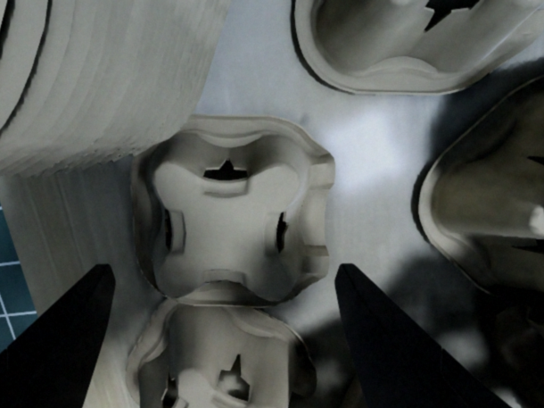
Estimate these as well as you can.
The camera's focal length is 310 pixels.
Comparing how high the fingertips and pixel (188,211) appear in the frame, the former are lower.
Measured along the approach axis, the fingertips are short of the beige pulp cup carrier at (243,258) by 2 cm.
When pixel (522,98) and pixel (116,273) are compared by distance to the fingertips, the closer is pixel (116,273).
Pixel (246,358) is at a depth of 18 cm.
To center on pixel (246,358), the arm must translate right.
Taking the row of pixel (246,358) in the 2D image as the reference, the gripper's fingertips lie above it.
